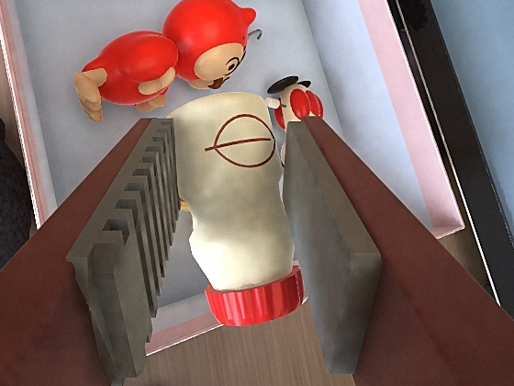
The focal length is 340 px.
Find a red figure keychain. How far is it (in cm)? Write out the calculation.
Pixel: (191, 53)
Endpoints: (83, 112), (255, 12)
Span in the image = √((255 - 83)² + (112 - 12)²) = 199 px
Actual span ≈ 10.3 cm
Depth = focal length × actual span / span in the image = 340 × 10.3 / 199 = 17.6 cm
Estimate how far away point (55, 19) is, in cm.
18.8
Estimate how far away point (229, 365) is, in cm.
18.8
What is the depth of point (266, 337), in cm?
19.8
